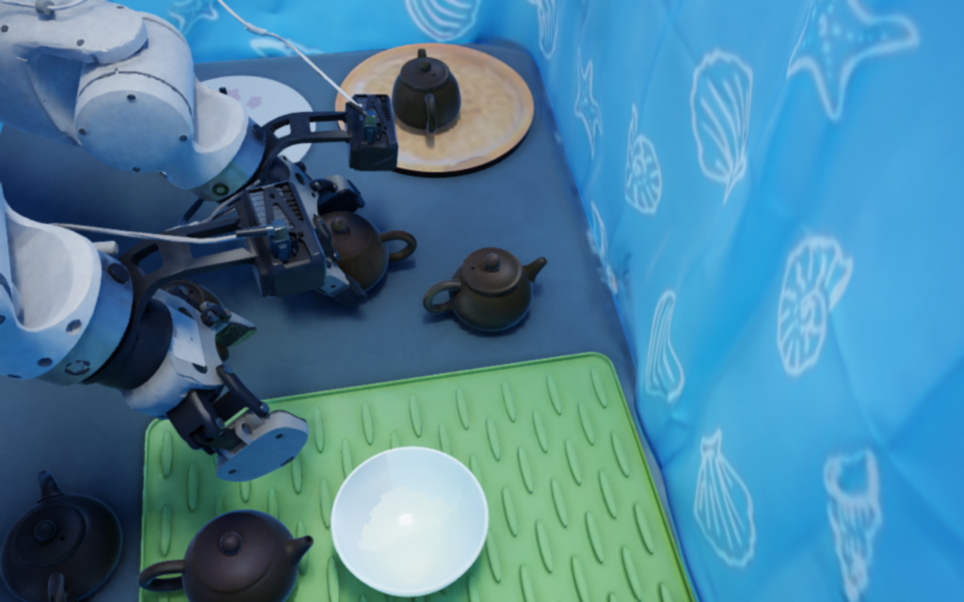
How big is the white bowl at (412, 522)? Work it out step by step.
Real size ≈ 11.1 cm
Edges: (354, 575), (464, 465)
Apparent size = √((464 − 354)² + (575 − 465)²) = 156 px
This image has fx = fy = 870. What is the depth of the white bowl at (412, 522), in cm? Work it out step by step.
Depth = focal length × real size / apparent size = 870 × 11.1 / 156 = 61.9 cm
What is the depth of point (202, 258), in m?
0.484
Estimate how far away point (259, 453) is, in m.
0.544
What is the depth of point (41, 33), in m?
0.587
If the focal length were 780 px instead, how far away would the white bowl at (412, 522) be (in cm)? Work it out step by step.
Depth = focal length × real size / apparent size = 780 × 11.1 / 156 = 55.5 cm
